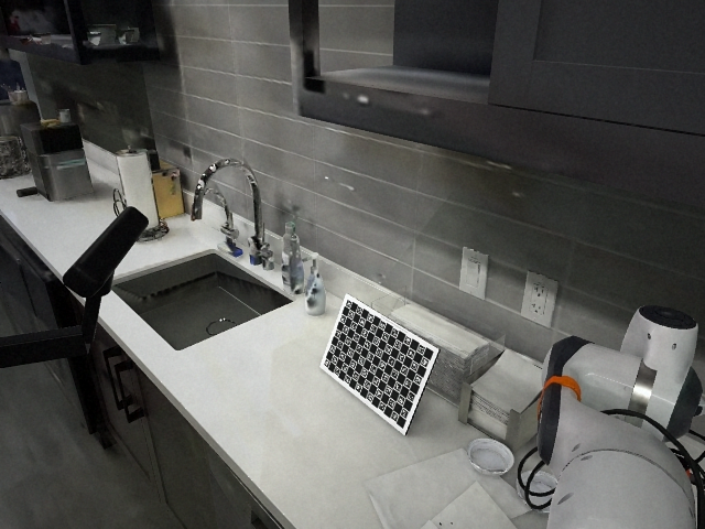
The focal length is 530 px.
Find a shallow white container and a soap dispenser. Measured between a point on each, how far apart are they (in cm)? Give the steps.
Shallow white container: at (501, 453), depth ≈ 108.0 cm
Soap dispenser: at (317, 293), depth ≈ 153.2 cm
Gap across the image ≈ 50.8 cm
Depth gap = 153.2 − 108.0 = 45.2 cm
Straight-line distance = √(gap across the image² + depth gap²) = √(50.8² + 45.2²) = 68.0 cm
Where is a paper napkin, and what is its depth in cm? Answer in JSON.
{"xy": [431, 479], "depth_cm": 102.3}
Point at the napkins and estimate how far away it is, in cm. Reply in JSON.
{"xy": [481, 416], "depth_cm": 113.0}
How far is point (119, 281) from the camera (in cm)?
178.5
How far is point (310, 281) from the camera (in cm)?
152.5
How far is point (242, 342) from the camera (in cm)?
144.3
